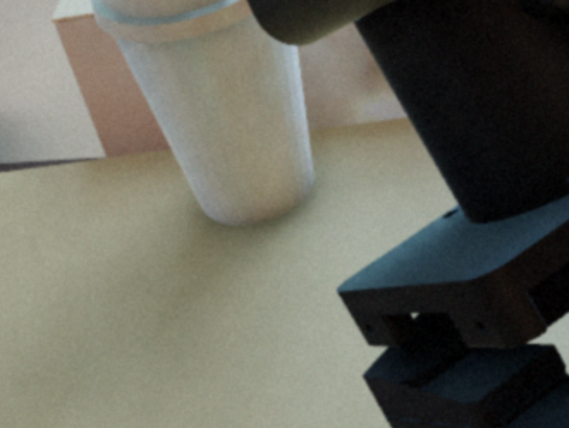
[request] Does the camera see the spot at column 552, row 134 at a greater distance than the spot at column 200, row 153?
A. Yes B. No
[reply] B
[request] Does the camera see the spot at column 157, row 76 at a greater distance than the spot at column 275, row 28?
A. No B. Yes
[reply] B
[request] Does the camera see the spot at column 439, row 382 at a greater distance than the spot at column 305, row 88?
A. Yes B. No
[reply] B
